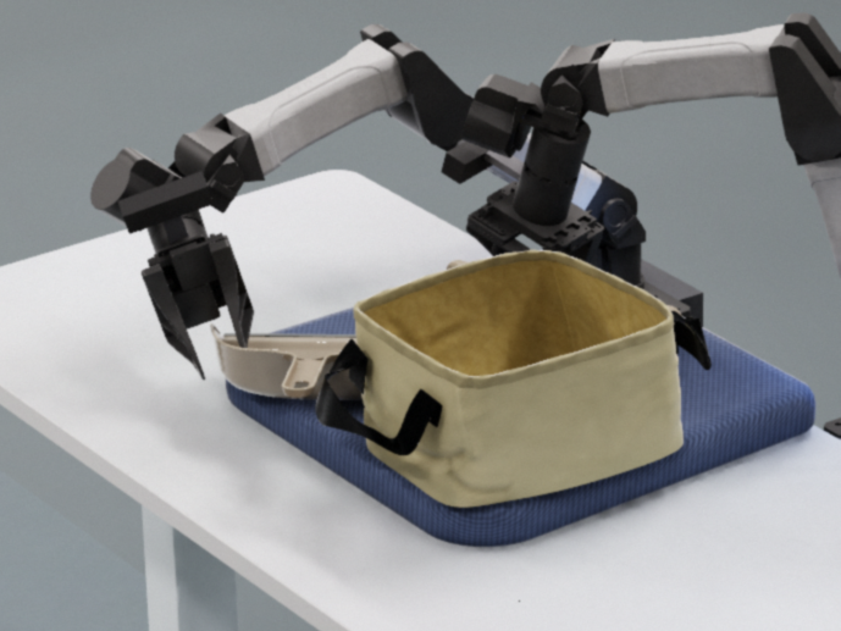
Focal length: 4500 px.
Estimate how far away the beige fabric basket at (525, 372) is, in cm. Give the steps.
Physical span ≈ 38.7 cm
Edges: (322, 424), (702, 329)
Span in pixels = √((702 − 322)² + (424 − 329)²) = 392 px
Distance = focal length × physical span ÷ span in pixels = 4500 × 38.7 ÷ 392 = 444.3 cm
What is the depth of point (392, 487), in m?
4.334
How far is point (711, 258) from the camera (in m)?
6.554
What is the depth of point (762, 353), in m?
6.270
